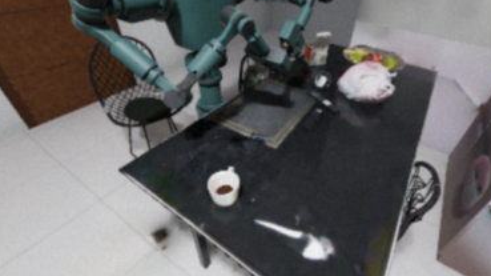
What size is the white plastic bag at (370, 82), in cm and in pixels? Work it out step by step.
Physical size ~ 24.4 cm
Endpoints: (342, 76), (395, 89)
Size in the image = sqrt((395 - 342)**2 + (89 - 76)**2) = 55 px
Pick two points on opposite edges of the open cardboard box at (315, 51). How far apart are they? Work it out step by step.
Physical size ~ 19.5 cm
Endpoints: (313, 65), (319, 33)
Size in the image = sqrt((319 - 313)**2 + (65 - 33)**2) = 33 px
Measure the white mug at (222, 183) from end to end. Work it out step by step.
Physical size ~ 10.1 cm
Endpoints: (217, 172), (232, 203)
Size in the image = sqrt((232 - 217)**2 + (203 - 172)**2) = 34 px
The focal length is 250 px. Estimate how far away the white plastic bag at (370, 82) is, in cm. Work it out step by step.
Distance = focal length * physical size / size in the image = 250 * 24.4 / 55 = 110.9 cm
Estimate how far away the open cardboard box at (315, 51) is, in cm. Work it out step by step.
Distance = focal length * physical size / size in the image = 250 * 19.5 / 33 = 147.7 cm
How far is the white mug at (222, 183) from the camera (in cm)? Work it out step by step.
Distance = focal length * physical size / size in the image = 250 * 10.1 / 34 = 74.3 cm
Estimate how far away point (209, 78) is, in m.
1.10
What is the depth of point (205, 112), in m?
1.19
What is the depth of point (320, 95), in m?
1.19
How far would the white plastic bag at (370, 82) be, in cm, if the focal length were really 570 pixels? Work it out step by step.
Distance = focal length * physical size / size in the image = 570 * 24.4 / 55 = 252.9 cm
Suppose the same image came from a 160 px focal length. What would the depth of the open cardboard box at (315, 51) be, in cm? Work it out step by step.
Distance = focal length * physical size / size in the image = 160 * 19.5 / 33 = 94.5 cm
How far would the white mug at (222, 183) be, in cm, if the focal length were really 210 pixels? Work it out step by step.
Distance = focal length * physical size / size in the image = 210 * 10.1 / 34 = 62.4 cm
